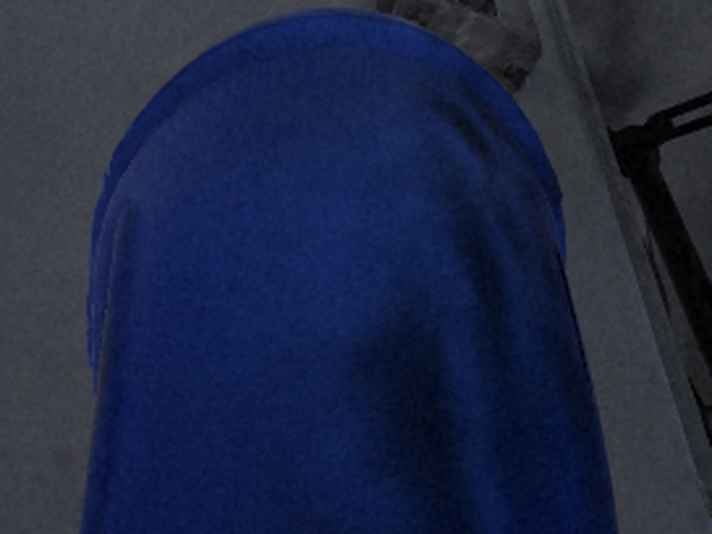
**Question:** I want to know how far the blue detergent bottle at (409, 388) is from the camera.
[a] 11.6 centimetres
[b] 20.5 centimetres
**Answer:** a

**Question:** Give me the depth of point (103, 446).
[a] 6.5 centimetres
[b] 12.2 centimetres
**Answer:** b

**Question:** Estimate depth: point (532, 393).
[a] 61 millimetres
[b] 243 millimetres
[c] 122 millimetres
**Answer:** c

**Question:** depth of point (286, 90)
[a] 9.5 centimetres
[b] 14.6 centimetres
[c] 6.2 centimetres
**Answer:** b

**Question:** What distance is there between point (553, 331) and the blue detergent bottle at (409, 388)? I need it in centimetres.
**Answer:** 2.0 centimetres

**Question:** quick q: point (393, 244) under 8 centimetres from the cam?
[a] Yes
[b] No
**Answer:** b

